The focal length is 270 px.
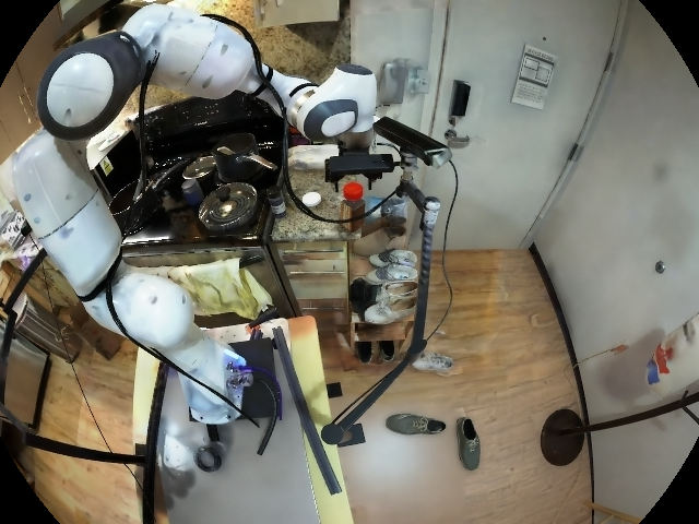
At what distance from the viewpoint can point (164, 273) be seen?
29.18 inches

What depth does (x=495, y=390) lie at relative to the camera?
1.257 m

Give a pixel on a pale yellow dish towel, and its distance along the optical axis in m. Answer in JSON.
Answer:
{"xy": [215, 278], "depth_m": 0.788}

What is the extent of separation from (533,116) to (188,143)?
5.600 feet

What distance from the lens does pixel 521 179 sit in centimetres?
133.0

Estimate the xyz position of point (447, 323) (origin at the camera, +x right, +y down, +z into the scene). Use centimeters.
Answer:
(59.2, 37.4, 152.9)

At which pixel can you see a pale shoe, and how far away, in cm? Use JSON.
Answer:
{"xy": [399, 305], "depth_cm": 110.1}

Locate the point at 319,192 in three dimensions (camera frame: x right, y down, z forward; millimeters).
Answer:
(-108, -250, 946)

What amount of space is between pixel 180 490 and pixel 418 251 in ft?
6.057

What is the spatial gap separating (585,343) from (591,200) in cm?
88.9

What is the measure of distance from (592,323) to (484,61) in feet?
5.141

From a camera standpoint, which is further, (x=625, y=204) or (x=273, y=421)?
(x=625, y=204)

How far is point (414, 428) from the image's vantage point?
3.660ft

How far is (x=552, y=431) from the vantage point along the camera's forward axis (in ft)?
3.354

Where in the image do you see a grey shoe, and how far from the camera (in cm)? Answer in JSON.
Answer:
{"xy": [472, 448], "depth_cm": 101.6}

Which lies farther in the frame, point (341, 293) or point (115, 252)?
point (341, 293)

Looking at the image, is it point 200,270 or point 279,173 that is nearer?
point 200,270

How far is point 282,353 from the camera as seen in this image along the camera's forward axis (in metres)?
0.652

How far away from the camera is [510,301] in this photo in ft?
5.236

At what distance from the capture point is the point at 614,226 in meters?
0.970
